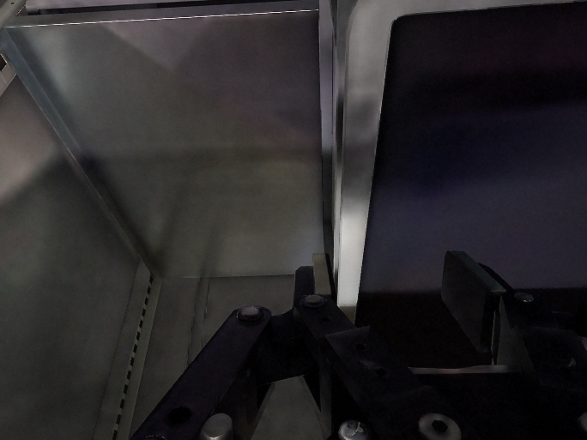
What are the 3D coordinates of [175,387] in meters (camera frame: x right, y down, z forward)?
(-0.025, 0.036, 0.086)

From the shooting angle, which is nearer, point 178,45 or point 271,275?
point 178,45

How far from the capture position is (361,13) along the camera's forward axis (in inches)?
5.13

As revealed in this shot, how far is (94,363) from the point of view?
2.290 feet

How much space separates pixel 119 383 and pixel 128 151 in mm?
426

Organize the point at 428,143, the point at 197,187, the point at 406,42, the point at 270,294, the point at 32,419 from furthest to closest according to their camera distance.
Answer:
the point at 270,294, the point at 197,187, the point at 32,419, the point at 428,143, the point at 406,42

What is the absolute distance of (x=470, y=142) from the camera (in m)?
0.193

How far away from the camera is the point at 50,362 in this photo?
58.0 centimetres

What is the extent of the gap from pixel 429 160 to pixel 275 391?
2.278 feet

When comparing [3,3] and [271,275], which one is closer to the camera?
[3,3]

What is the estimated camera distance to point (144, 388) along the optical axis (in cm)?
79.5

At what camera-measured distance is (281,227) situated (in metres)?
0.770

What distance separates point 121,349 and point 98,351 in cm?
6.7

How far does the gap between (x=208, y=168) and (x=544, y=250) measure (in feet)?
1.609

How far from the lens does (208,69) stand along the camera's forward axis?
1.654 ft

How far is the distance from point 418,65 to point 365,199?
0.070m

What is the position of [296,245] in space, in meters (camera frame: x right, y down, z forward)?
(0.006, 0.052, 0.820)

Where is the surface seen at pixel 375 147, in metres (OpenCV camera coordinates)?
(0.036, -0.032, 0.178)

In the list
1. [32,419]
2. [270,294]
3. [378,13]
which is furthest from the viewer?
[270,294]

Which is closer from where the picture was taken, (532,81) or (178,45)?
(532,81)

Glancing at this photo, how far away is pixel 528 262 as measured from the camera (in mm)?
283

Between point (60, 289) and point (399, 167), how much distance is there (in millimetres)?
587

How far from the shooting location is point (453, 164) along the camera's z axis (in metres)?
0.205
